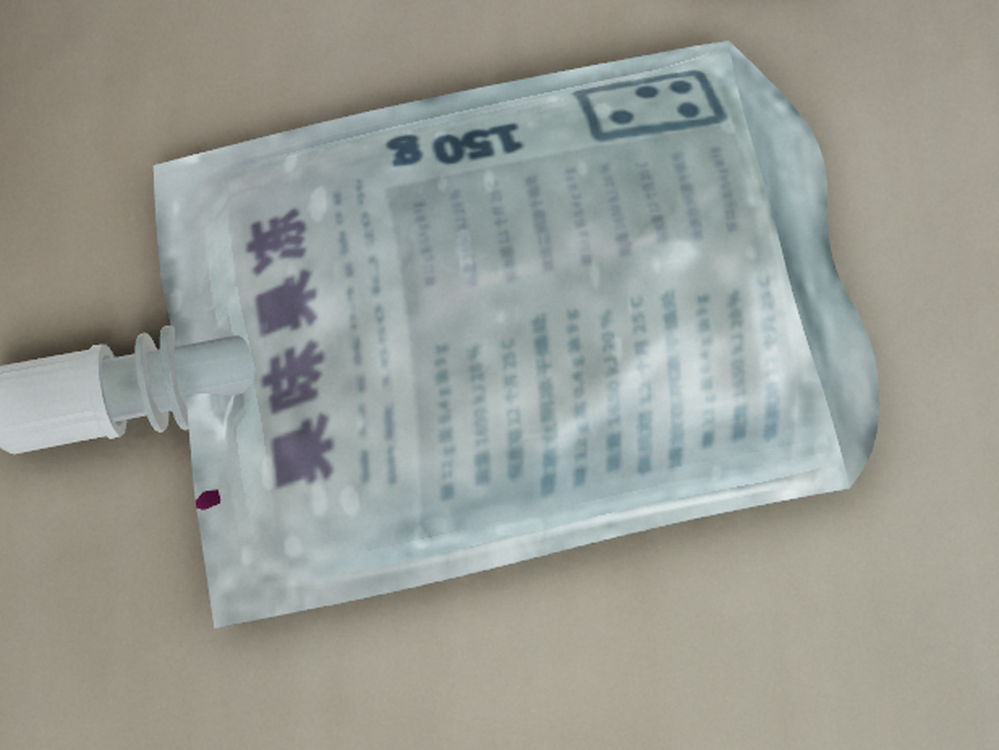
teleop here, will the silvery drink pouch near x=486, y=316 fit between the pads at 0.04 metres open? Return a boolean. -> false
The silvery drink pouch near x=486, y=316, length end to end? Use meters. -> It comes to about 0.123 metres.
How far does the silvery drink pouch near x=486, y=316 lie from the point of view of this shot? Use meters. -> The depth is 0.192 metres.
